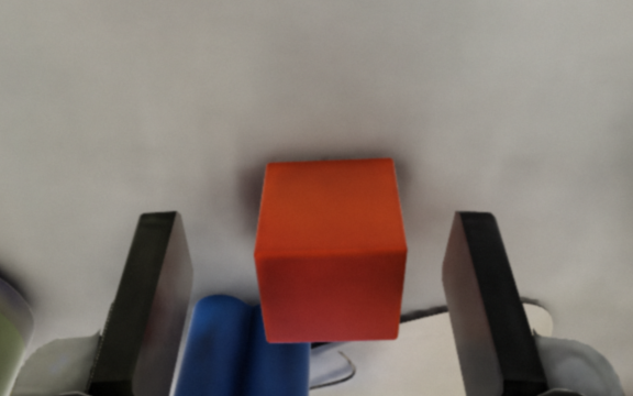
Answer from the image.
how much further back is the surface at (430, 323) compared to the red block at (331, 292)
(in inches)
Answer:
around 2.2 inches
Please tell me the depth of the surface at (234, 21) as seen from the camera. (in inches)
Answer:
around 4.3 inches
Could you estimate how far the surface at (181, 1) is from the camera, in inches?
Answer:
around 4.2 inches
Along the viewing direction, how far away is the surface at (303, 204), in inches?
Answer:
around 4.7 inches
